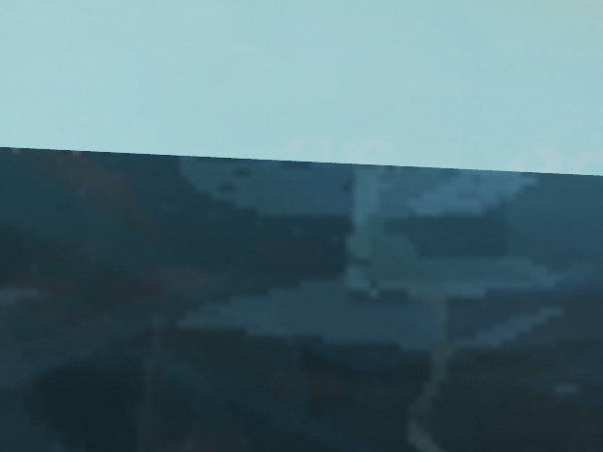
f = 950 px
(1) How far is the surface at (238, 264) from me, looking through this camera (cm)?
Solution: 19.7 cm.
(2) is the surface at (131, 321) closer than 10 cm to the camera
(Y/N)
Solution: N.
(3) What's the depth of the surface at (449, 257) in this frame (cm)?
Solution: 20.2 cm.
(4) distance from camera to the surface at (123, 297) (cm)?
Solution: 18.8 cm.
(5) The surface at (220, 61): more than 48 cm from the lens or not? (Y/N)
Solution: N.
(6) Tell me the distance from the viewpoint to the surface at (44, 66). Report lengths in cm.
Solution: 21.2 cm.
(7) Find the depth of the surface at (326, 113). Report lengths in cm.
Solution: 21.9 cm.
